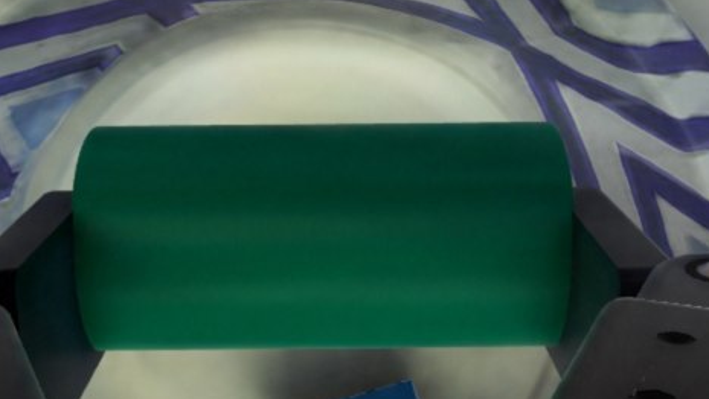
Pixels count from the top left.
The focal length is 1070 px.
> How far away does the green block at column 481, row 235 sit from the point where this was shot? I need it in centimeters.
12.6 centimetres
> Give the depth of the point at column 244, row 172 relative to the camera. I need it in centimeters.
12.8 centimetres
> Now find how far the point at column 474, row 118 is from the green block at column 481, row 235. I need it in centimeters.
6.3 centimetres
